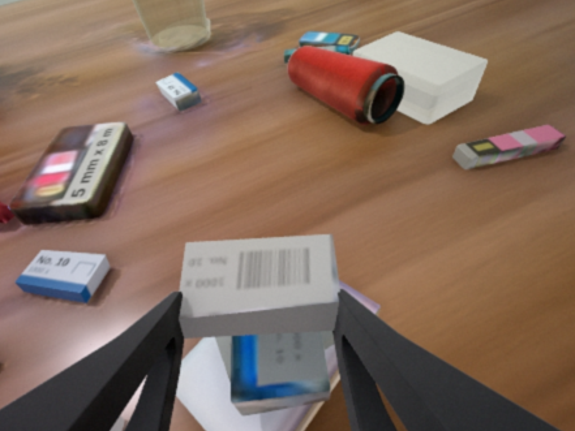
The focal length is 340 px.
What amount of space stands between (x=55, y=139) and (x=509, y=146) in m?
0.39

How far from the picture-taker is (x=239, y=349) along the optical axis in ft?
0.44

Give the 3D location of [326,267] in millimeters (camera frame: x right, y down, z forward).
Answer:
(12, 18, 115)

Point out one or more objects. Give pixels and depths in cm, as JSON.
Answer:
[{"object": "flat printed case", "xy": [81, 176], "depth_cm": 26.2}, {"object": "red cylinder", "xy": [380, 83], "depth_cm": 28.0}]

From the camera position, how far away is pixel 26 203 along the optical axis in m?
0.24

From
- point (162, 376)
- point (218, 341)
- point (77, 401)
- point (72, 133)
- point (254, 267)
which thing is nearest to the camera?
point (77, 401)

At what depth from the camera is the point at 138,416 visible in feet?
0.28

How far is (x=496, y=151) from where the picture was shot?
26.4cm

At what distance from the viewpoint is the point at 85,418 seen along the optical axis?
5.0 centimetres

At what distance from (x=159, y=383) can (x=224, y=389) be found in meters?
0.07

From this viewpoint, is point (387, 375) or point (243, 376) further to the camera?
point (243, 376)

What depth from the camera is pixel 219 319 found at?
0.10 m

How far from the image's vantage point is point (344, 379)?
0.10 metres

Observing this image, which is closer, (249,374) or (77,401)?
(77,401)

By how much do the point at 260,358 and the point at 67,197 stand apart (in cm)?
21.1

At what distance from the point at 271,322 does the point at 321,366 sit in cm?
3.4

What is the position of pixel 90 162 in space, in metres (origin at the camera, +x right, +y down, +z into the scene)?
(-0.172, -0.047, 0.274)

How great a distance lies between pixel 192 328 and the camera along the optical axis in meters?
0.11
